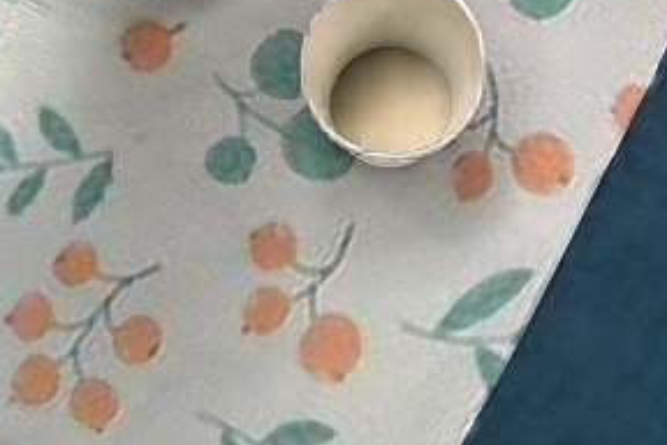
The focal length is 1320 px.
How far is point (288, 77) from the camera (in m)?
0.587
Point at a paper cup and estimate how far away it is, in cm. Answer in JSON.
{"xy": [392, 35], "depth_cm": 56.8}
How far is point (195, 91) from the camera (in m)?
0.585
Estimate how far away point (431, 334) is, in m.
0.568
